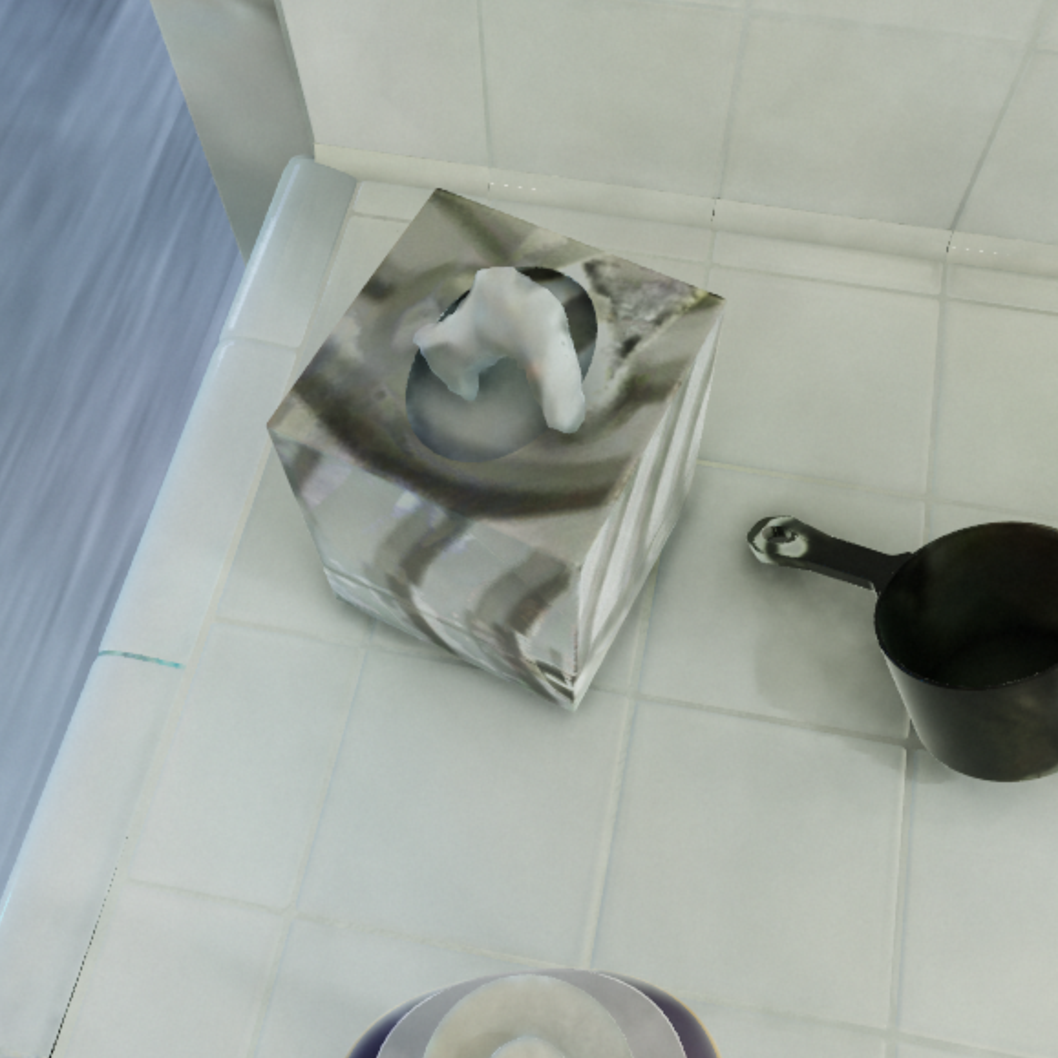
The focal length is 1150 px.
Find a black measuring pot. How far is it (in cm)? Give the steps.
Location: (983, 625)
Opposite edges: (929, 750), (934, 539)
Size in pixels = √((934 − 929)² + (750 − 539)²) = 211 px
Real size ≈ 7.9 cm
Distance from the camera = focal length × real size ÷ size in pixels = 1150 × 7.9 ÷ 211 = 43.1 cm
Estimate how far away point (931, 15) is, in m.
0.450
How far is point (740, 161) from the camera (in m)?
0.533
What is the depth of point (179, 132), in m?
1.836
